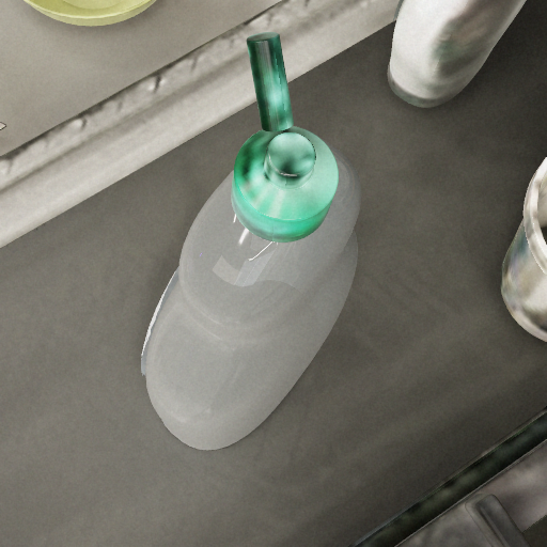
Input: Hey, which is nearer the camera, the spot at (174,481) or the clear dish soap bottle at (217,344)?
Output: the clear dish soap bottle at (217,344)
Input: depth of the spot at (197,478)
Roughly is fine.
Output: ~48 cm
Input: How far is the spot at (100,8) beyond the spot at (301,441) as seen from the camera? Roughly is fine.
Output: ~19 cm
